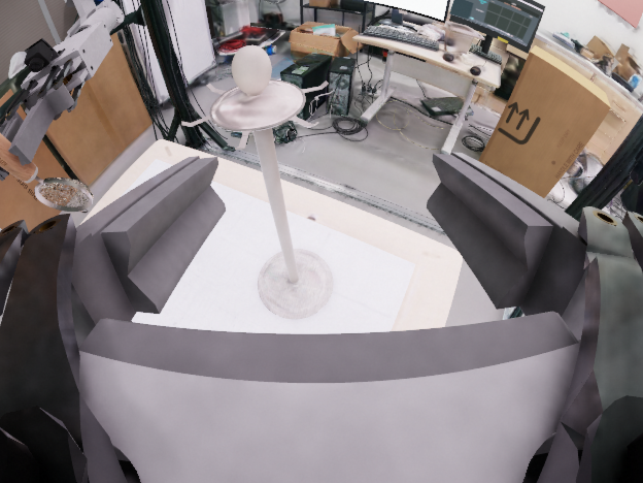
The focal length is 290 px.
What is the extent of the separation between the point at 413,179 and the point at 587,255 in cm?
163.1

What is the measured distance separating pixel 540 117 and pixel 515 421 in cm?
174.9

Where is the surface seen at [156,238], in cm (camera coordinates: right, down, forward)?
(-4.0, -0.1, 6.1)

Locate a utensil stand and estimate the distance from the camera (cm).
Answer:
(294, 294), 51.9 cm

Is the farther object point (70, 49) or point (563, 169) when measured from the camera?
point (563, 169)

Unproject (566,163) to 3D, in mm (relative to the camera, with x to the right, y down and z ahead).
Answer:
(1384, -442, 1152)

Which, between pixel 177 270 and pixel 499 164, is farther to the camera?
pixel 499 164

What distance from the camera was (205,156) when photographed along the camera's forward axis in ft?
2.501

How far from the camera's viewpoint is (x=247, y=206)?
64.4 cm

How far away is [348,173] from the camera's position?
155.1cm

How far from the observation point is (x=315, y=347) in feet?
0.074

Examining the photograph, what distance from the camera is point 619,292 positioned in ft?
0.059

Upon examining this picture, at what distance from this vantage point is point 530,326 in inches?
0.88

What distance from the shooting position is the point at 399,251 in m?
0.609

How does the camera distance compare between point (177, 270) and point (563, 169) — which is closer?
point (177, 270)

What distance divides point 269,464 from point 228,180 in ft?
2.492

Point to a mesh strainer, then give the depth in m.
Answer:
(29,174), 0.145 m

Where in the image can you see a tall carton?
(543, 104)

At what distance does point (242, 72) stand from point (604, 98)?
173.9 cm

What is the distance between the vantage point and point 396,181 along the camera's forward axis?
1.531 meters
